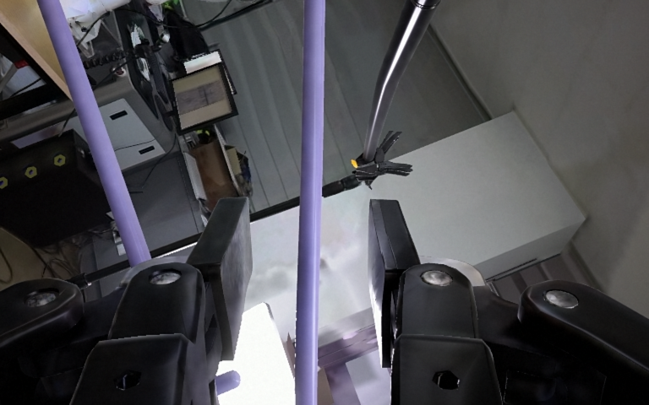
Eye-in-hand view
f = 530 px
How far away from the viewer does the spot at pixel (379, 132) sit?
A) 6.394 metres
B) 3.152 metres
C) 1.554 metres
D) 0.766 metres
D)
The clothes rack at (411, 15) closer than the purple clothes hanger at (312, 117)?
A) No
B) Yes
A)
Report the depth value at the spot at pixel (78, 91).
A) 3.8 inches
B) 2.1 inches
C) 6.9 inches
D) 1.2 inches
C)
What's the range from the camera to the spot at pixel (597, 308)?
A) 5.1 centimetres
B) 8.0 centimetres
B)
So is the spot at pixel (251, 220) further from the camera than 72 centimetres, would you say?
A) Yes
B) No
A)
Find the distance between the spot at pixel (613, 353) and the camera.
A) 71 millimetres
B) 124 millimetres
A)
